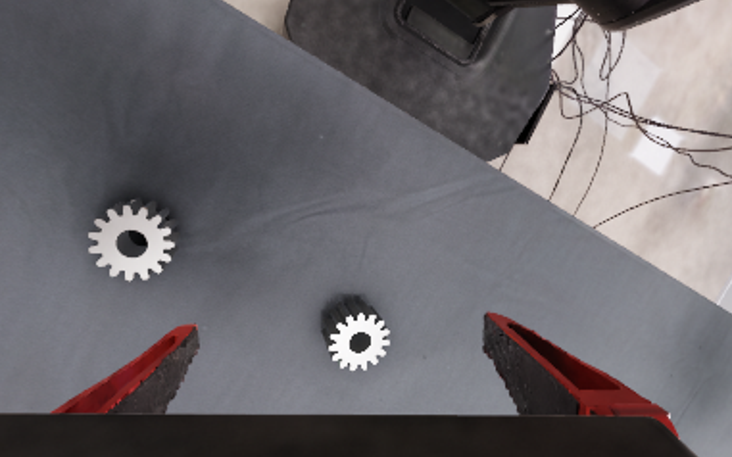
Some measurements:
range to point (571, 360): 0.105 m.
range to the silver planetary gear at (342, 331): 0.256 m.
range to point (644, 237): 1.574 m.
